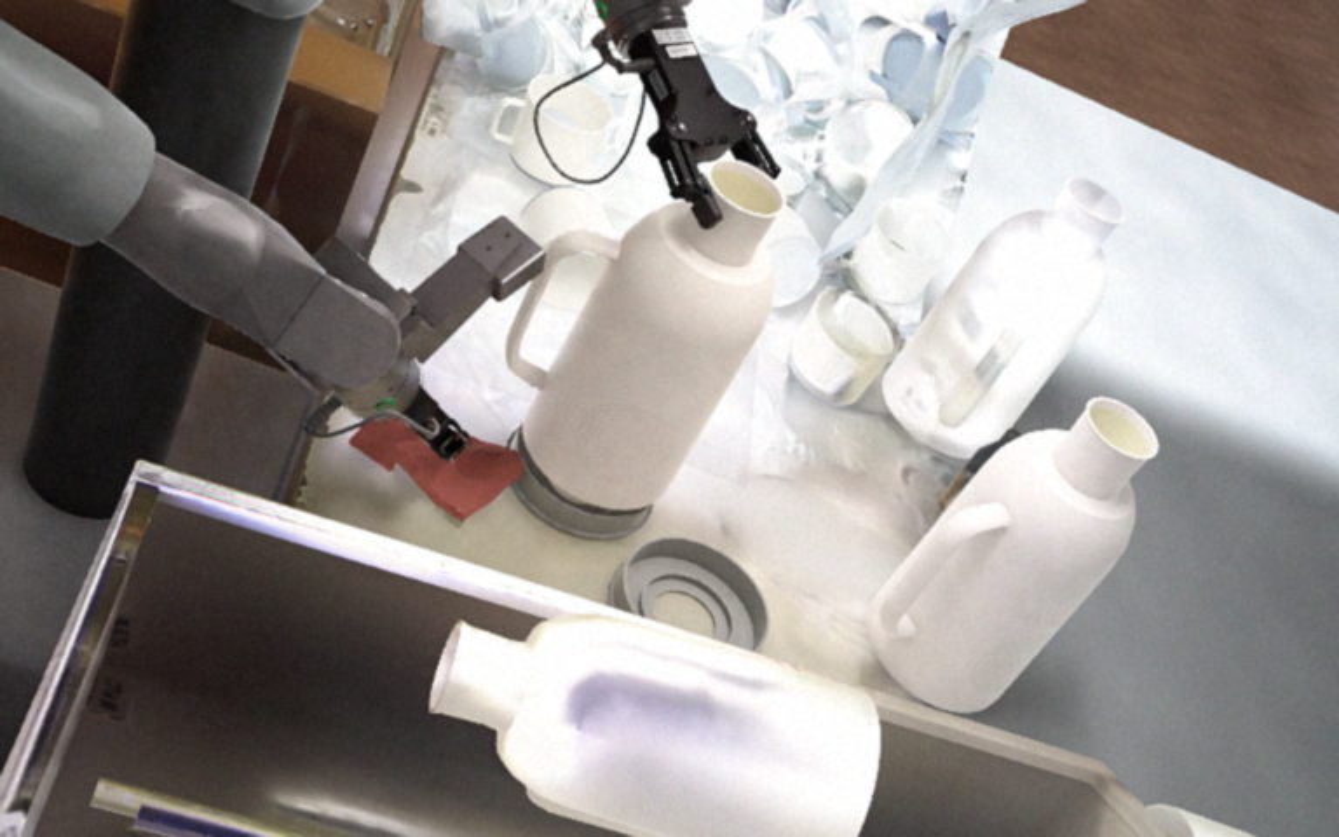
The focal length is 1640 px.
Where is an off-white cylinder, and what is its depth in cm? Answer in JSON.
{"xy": [844, 330], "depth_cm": 161.2}
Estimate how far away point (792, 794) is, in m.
1.041
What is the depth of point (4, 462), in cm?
157.3
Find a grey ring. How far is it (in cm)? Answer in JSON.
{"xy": [673, 558], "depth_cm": 133.3}
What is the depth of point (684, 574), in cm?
131.7
